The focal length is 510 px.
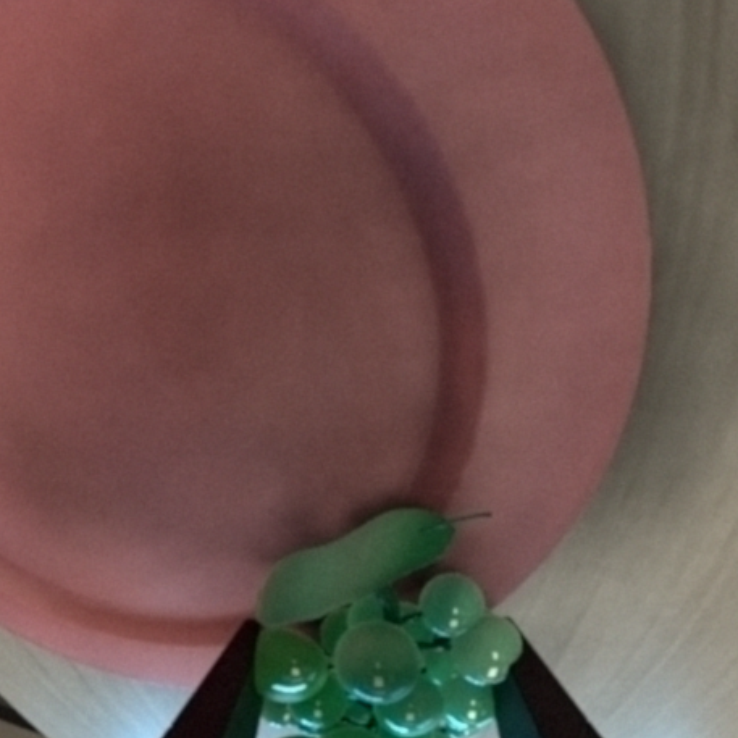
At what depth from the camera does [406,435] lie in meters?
0.102

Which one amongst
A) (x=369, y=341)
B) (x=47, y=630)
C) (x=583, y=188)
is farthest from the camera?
(x=47, y=630)

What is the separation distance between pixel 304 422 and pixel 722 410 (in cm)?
10.4

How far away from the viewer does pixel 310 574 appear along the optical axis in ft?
0.306

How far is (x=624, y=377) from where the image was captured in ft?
0.282

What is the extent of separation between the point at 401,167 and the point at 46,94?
0.214ft

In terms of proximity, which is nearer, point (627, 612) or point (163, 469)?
point (163, 469)

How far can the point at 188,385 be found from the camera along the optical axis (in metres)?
0.096

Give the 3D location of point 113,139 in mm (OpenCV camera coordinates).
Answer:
(-43, -40, 73)

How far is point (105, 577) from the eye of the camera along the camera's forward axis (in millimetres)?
129

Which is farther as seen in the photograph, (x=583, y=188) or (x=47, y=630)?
(x=47, y=630)

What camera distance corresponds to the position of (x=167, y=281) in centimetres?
8.6

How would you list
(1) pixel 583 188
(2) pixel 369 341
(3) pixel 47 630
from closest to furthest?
(1) pixel 583 188, (2) pixel 369 341, (3) pixel 47 630

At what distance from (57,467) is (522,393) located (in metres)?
0.108

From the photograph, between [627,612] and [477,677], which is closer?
[477,677]

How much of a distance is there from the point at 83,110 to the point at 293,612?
101 millimetres

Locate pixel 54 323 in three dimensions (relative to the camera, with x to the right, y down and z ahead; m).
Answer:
(-0.064, -0.010, 0.089)

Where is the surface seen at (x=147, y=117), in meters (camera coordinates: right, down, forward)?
(-0.037, -0.043, 0.072)

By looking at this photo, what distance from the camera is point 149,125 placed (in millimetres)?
73

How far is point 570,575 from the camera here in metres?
0.136

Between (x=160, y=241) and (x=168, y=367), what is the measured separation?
0.083 ft

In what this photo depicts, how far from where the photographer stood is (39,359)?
92mm

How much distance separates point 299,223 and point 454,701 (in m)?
0.106
